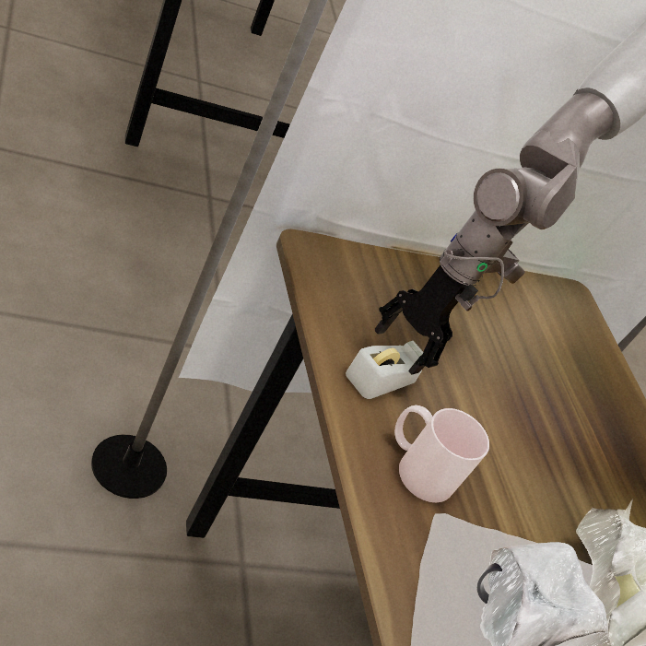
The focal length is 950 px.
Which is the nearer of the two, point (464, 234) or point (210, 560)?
point (464, 234)

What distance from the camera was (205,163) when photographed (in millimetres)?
2847

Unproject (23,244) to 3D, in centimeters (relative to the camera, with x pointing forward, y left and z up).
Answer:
(231.7, 73.0, 18.9)

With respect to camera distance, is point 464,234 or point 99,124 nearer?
point 464,234

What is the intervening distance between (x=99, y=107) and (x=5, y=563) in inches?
61.25

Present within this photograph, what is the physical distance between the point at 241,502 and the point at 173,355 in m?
0.45

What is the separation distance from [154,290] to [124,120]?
70.9 centimetres

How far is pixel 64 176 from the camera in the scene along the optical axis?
2556 millimetres

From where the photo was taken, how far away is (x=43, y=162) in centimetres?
256.2

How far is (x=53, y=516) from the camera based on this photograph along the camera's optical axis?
182.4cm

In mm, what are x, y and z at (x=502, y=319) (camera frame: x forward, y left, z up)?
(1545, -292, 5)

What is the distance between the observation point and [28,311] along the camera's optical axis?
7.122 feet

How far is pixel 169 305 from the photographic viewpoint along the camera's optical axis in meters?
2.37

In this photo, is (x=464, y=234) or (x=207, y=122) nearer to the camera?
(x=464, y=234)

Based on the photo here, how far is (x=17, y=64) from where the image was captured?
2829 millimetres

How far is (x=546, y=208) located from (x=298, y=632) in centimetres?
109.8

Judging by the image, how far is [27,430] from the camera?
1.94 metres
